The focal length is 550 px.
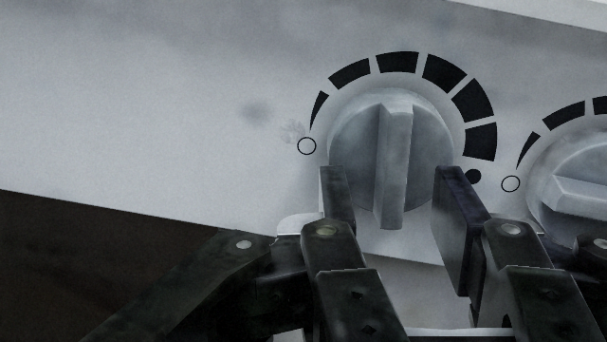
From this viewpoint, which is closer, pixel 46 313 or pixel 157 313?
pixel 157 313

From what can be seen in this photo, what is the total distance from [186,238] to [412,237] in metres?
0.345

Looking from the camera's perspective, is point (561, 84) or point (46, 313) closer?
point (561, 84)

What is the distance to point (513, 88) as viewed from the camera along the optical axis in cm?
17.5

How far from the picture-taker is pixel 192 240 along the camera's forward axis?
50.7 centimetres

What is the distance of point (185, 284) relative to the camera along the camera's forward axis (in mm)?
103

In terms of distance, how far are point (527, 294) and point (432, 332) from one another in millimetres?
17

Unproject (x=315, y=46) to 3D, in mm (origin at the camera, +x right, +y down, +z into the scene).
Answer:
(4, -39, 170)

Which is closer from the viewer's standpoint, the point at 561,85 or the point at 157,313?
the point at 157,313

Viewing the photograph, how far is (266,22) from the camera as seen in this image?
16.8 centimetres

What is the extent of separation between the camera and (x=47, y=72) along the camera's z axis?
17.5cm

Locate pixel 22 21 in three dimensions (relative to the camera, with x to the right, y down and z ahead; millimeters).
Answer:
(-87, -46, 169)

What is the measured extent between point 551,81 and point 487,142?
2.7cm

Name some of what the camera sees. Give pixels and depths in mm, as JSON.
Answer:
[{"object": "hob knob", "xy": [387, 177], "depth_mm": 162}]

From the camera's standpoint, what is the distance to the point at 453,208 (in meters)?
0.143

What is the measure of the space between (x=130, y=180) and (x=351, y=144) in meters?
0.078

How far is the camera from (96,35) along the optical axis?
17.0cm

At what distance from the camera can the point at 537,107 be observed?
17.7 centimetres
